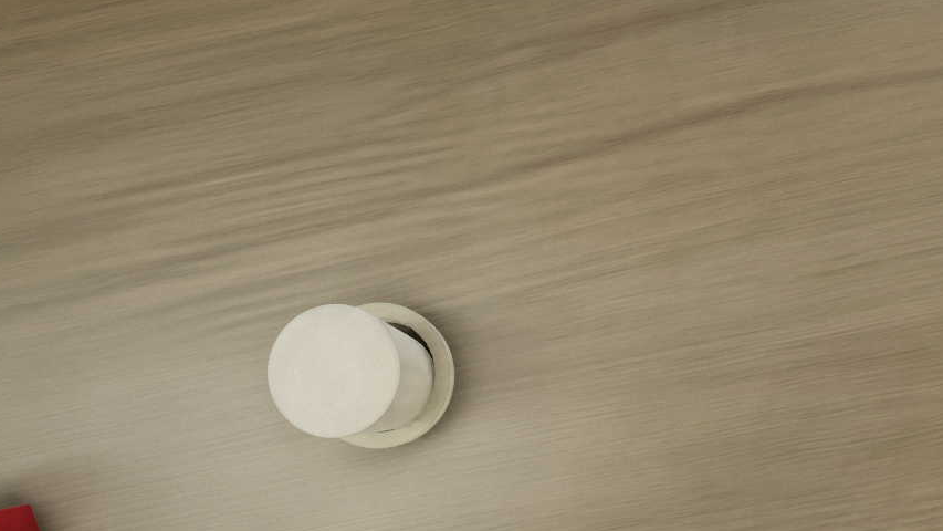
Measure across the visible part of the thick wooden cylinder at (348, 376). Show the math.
True span ≈ 2.9 cm
Endpoints: (315, 435), (381, 319)
Span in pixels = √((381 - 315)² + (435 - 319)²) = 133 px
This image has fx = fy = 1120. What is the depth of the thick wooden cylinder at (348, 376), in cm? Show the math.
Distance from the camera = focal length × true span / span in pixels = 1120 × 2.9 / 133 = 24.4 cm
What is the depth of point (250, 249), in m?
0.342
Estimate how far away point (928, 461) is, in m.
0.337
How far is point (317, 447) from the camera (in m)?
0.335
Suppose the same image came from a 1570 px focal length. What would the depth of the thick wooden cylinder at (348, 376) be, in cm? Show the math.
Distance from the camera = focal length × true span / span in pixels = 1570 × 2.9 / 133 = 34.2 cm
